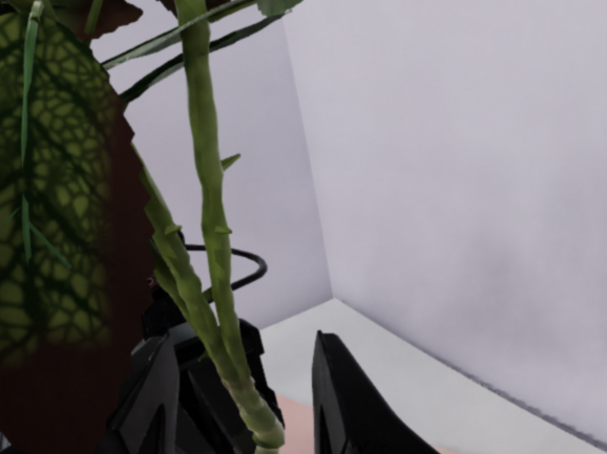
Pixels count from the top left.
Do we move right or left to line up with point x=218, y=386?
Left.

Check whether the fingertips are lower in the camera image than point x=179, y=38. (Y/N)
Y.

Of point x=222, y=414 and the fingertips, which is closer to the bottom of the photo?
Point x=222, y=414.

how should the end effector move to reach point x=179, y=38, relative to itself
1.1 cm to the left / 6.5 cm up / 1.3 cm forward.

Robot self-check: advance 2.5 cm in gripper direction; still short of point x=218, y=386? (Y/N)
Y.

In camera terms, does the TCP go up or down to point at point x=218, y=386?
Down.

